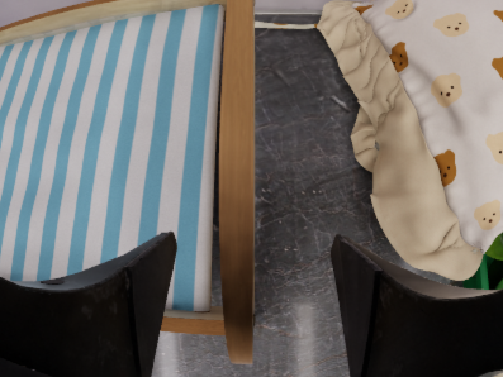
Aligning the TCP with the white bear print pillow seen at [451, 115] requires a shift to the right.
From the end effector fingertips to the point at [62, 20] it is 39.5 cm.
Moving straight along its axis, the tool tip reaches the level of the white bear print pillow seen at [451, 115] after 16.3 cm.
For the fingertips to be even with the point at [475, 18], the arm must advance 24.3 cm.
The axial distance from the jaws to the point at [0, 223] is 7.3 cm.
